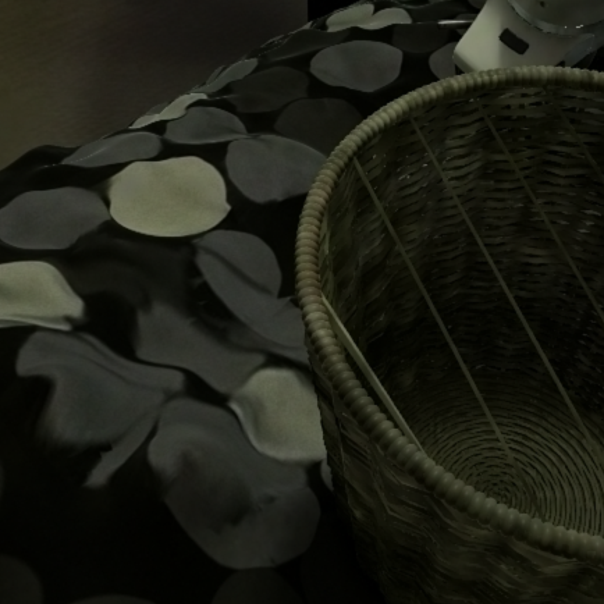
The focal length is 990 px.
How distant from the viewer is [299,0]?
2.180 m

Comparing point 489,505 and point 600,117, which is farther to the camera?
point 600,117

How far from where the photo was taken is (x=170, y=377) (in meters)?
0.705

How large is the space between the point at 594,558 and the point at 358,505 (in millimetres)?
164

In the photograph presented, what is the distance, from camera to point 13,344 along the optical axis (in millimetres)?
698

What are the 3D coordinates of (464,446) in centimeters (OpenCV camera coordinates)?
(11.3, 10.0, 69.8)

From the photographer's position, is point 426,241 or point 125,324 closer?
point 426,241

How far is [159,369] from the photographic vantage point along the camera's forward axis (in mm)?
716

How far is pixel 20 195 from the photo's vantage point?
83.9cm

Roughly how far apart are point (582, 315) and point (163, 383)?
0.292 m

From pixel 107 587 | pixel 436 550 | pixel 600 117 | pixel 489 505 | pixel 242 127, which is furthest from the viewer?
pixel 242 127

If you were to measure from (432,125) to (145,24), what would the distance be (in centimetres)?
171.7

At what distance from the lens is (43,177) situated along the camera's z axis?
857 millimetres

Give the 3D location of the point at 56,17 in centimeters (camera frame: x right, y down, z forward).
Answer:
(-54.1, -62.7, 215.3)

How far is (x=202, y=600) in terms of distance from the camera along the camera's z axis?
615mm

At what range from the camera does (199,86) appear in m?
1.100

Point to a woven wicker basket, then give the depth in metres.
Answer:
[500, 560], 0.433 metres

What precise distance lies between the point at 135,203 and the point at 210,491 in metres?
0.315
